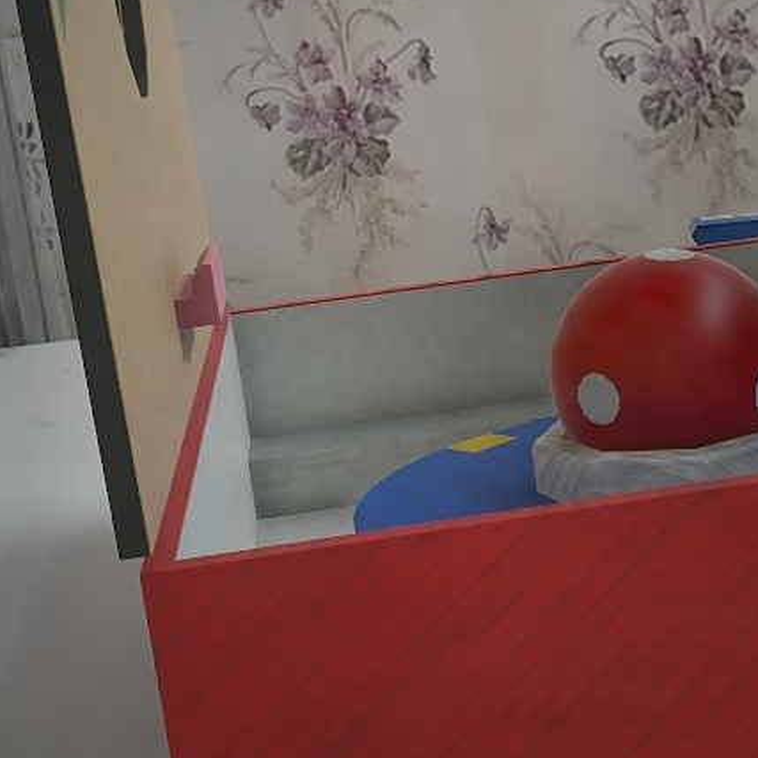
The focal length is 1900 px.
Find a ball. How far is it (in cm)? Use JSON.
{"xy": [671, 366], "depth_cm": 47.1}
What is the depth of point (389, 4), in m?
1.101
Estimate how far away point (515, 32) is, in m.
1.107
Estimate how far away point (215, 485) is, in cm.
47.2
